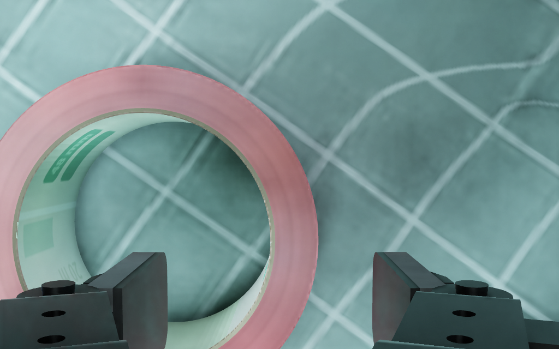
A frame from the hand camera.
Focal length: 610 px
The alignment correction needed for pixel (x=349, y=69) in the gripper's own frame is 2.7 cm right and 6.1 cm up.
For a straight-on approach to pixel (x=181, y=140), shift the end effector 3.3 cm left and 3.5 cm up.
My fingers reach pixel (x=425, y=71) once I move 5.5 cm right, 6.0 cm up and 8.8 cm forward.
Pixel (x=181, y=140) lies ahead of the gripper tips, along the gripper axis, by 8.9 cm.
